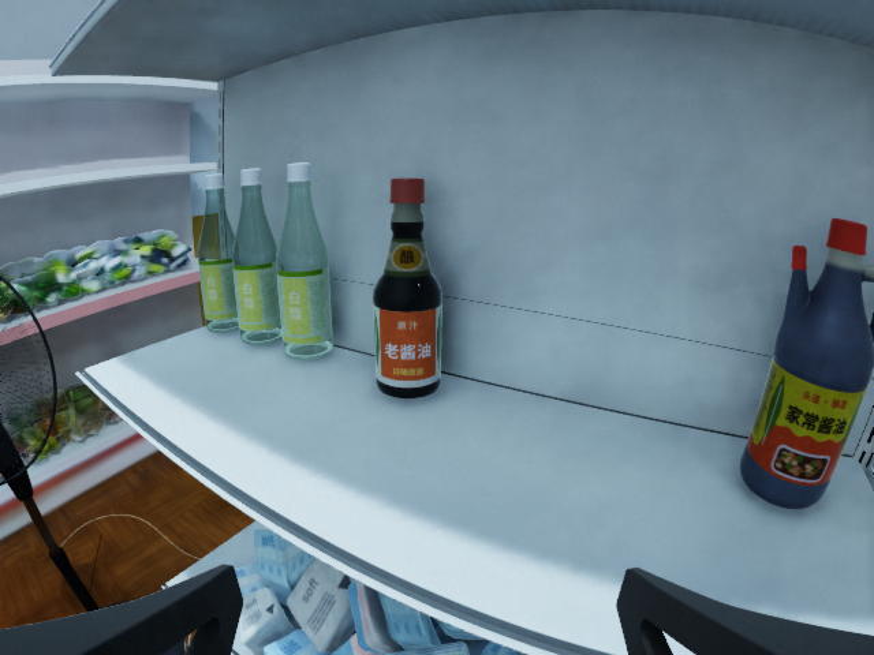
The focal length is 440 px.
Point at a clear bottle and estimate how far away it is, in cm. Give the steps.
Position in the image: (312, 258)
Edge pixels: (297, 181), (307, 360)
Size in pixels = √((307 - 297)² + (360 - 181)²) = 179 px
Physical size ≈ 21.7 cm
Depth = focal length × physical size / size in pixels = 440 × 21.7 / 179 = 53.3 cm
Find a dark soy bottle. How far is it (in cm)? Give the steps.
Position in the image: (398, 332)
Edge pixels: (407, 203), (407, 398)
Size in pixels = 398 - 203 = 195 px
Physical size ≈ 19.1 cm
Depth = focal length × physical size / size in pixels = 440 × 19.1 / 195 = 43.1 cm
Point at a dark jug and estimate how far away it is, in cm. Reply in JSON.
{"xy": [807, 426], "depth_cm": 23.1}
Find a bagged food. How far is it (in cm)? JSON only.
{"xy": [37, 273], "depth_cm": 124.6}
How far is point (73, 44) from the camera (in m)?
0.290
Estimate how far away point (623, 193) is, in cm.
36.1
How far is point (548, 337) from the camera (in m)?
0.437
